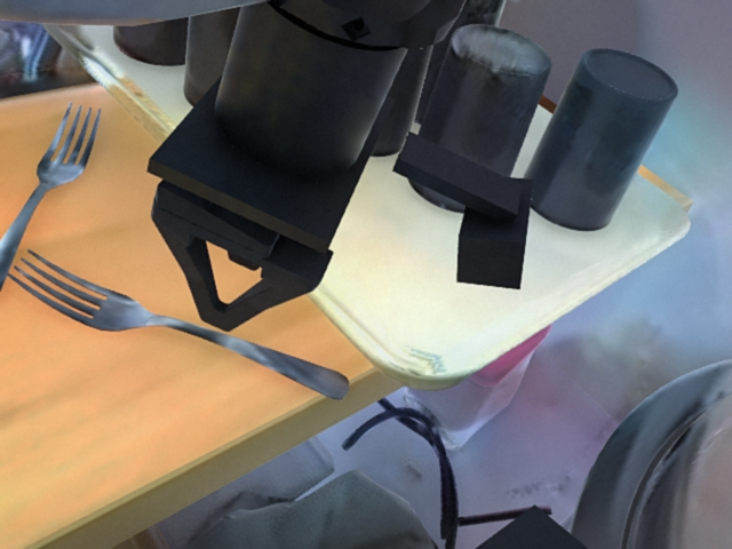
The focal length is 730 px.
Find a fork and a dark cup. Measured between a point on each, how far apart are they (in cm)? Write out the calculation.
Fork: pixel (124, 311), depth ≈ 38.0 cm
Dark cup: pixel (595, 136), depth ≈ 46.1 cm
Difference across the image ≈ 29.1 cm
Depth difference = 46.1 - 38.0 = 8.1 cm
Total distance = √(difference across the image² + depth difference²) = √(29.1² + 8.1²) = 30.2 cm
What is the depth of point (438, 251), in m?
0.463
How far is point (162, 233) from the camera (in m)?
0.275
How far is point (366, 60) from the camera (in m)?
0.228
